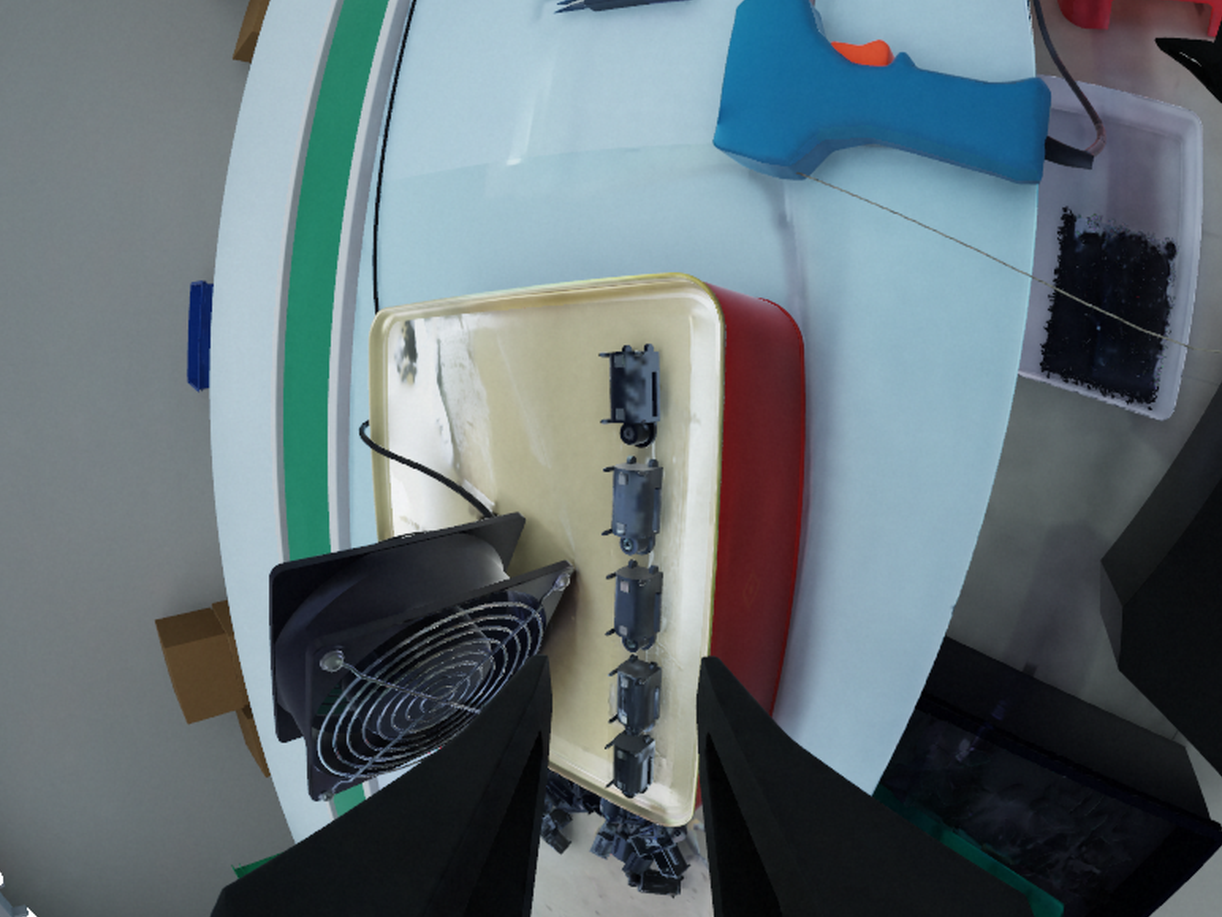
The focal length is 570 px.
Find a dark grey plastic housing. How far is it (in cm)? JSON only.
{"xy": [638, 629], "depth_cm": 20.5}
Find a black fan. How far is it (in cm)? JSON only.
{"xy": [339, 651], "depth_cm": 15.1}
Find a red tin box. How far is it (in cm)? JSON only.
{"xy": [759, 509], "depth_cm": 21.0}
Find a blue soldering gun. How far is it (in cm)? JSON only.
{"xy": [834, 103], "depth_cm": 18.4}
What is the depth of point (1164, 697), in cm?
44.3
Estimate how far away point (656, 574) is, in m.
0.209
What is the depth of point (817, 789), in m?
0.055
